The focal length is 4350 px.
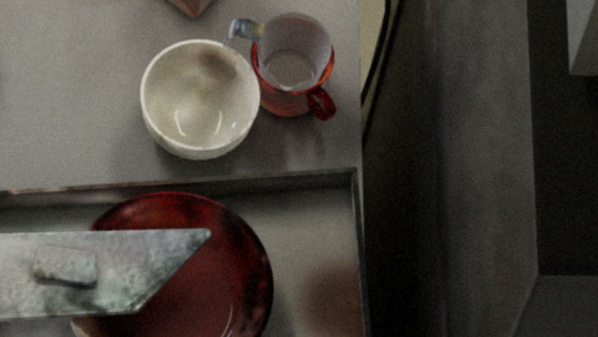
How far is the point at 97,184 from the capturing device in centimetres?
453.5

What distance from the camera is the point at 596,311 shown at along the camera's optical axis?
12.858 feet

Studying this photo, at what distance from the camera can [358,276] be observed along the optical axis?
178.86 inches

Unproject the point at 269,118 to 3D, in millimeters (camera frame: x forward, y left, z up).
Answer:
(4672, 32, 53)

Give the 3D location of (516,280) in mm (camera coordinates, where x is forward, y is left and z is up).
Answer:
(3960, -198, -102)

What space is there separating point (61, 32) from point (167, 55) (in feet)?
0.452

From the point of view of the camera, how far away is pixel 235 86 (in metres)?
4.654

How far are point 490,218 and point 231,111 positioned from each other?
57.6cm

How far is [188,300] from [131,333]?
2.75 inches

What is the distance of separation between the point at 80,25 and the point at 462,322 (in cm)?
60.6

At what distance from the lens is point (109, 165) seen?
4.637 m

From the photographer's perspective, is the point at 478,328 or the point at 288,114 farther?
the point at 288,114

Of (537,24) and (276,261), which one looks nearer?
(537,24)

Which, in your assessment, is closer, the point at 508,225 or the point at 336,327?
the point at 508,225

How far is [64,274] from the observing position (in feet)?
14.661

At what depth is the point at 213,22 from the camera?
4.709m

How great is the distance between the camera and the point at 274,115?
4674 millimetres
